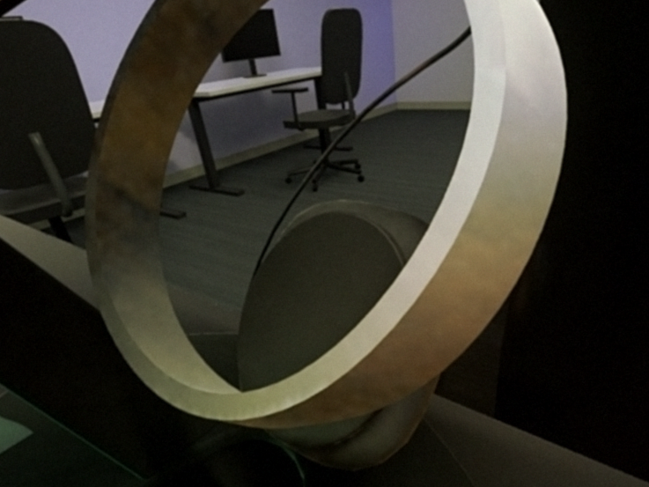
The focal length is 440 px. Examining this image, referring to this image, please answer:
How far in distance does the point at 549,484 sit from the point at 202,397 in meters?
0.11

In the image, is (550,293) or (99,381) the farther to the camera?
(550,293)

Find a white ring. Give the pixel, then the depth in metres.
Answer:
(315, 384), 0.052 metres

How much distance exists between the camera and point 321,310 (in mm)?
88

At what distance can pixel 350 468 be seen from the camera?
3.17 inches

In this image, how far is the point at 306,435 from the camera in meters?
0.08

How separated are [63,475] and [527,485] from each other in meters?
0.15

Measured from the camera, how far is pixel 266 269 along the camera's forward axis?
99 mm

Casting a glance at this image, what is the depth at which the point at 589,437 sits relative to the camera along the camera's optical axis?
524 mm

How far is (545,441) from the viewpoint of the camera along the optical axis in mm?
132

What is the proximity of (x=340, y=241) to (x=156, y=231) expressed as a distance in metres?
0.04

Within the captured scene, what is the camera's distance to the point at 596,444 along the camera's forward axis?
52.4 cm

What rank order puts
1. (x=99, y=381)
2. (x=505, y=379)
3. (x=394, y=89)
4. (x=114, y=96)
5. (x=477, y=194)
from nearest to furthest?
(x=477, y=194), (x=114, y=96), (x=99, y=381), (x=394, y=89), (x=505, y=379)

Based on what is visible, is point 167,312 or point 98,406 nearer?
point 167,312

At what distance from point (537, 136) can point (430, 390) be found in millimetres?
49

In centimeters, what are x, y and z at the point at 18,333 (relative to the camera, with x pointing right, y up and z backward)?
(-6.6, -2.1, -10.3)

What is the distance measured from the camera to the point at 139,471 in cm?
13.3

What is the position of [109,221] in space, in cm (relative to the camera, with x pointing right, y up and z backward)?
(-4.2, 0.3, -9.4)
